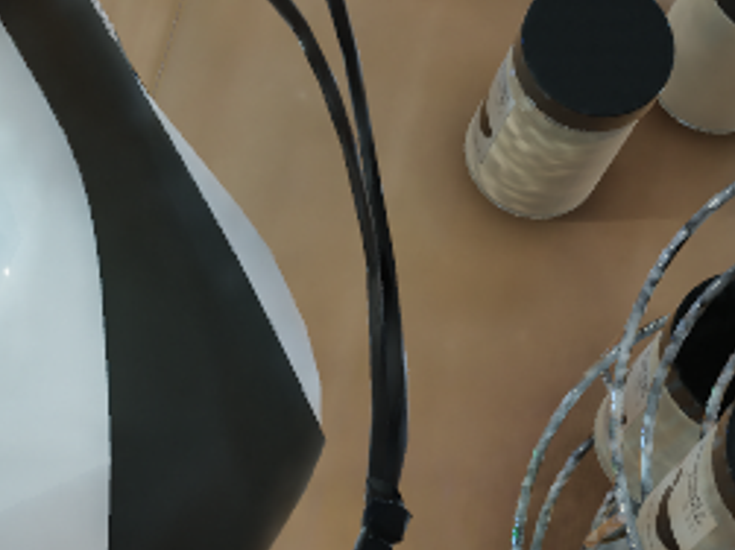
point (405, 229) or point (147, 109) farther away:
point (405, 229)
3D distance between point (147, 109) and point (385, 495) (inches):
7.5
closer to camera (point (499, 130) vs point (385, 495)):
point (385, 495)
